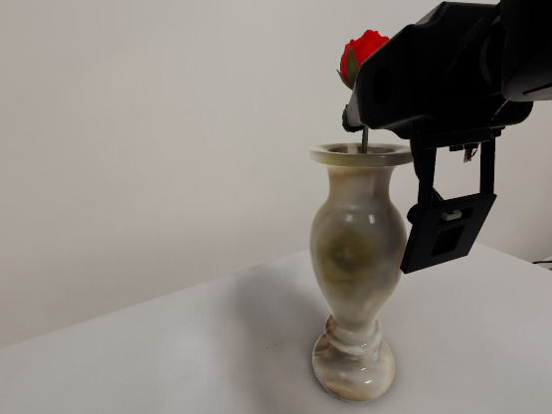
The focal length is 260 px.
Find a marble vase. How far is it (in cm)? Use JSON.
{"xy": [348, 219], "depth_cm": 16.7}
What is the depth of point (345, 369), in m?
0.214
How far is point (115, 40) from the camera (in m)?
0.498
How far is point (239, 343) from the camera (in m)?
0.266
